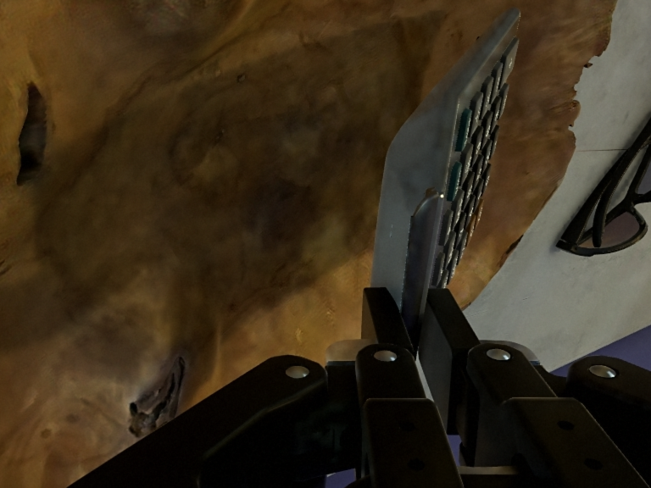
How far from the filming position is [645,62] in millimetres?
428

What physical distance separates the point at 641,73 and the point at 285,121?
31.0 centimetres

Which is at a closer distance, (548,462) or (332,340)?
(548,462)

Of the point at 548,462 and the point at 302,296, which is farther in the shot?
the point at 302,296

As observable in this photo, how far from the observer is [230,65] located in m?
0.204

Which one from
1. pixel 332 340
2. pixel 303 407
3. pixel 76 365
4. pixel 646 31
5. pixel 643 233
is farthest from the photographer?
pixel 643 233

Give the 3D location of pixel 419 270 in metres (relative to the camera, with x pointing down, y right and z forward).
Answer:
(0.006, 0.021, 0.142)

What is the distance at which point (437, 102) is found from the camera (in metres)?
0.168

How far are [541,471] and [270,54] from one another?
0.167 meters

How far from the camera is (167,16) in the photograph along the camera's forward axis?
16.5 centimetres

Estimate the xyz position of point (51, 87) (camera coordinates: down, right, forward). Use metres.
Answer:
(-0.040, -0.071, 0.156)

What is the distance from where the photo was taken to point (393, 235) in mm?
154

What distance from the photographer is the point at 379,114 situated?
26.3 centimetres

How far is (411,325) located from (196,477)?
76 mm

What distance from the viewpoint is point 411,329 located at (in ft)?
0.503

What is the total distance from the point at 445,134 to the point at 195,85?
0.290 feet

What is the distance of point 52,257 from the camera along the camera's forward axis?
18.1 cm
